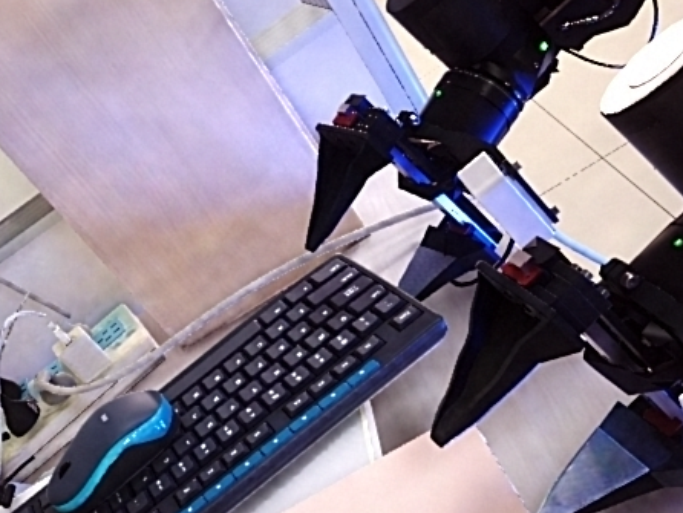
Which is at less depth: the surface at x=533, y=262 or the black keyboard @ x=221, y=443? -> The surface at x=533, y=262.
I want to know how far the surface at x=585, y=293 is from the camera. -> About 39.9cm.
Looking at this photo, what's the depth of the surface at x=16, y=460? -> About 80.0cm.
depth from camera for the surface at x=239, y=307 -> About 82.5cm.
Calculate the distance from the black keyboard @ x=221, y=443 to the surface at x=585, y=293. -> About 27.0cm.
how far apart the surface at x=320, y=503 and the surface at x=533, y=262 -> About 18.8cm.
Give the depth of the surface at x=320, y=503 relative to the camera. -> About 50.2cm.
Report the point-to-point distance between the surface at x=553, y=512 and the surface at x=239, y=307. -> About 41.0cm.
